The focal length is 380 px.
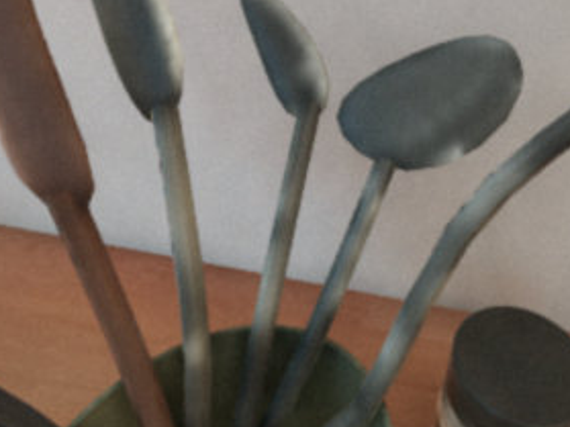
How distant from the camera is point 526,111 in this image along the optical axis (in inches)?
9.28

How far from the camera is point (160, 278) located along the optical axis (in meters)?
0.47

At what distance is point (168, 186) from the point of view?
191 mm

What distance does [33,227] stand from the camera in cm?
55.9

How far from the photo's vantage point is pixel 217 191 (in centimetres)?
41.0

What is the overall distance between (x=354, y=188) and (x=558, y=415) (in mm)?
236

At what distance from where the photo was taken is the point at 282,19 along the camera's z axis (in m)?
0.19

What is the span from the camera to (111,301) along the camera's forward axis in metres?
0.18

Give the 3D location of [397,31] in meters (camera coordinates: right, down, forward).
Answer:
(0.082, -0.129, 0.253)

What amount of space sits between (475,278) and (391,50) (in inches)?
8.84

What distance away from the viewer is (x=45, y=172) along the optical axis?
178 millimetres

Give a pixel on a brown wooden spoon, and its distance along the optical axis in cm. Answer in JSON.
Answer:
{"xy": [13, 80], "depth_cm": 17.1}

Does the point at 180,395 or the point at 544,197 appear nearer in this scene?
the point at 180,395

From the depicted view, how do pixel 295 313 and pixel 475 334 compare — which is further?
pixel 295 313

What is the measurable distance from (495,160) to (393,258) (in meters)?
0.14

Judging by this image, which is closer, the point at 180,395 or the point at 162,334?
the point at 180,395

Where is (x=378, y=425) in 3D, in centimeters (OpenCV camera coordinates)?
(4.4, 9.1, 16.3)

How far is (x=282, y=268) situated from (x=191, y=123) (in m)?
0.23
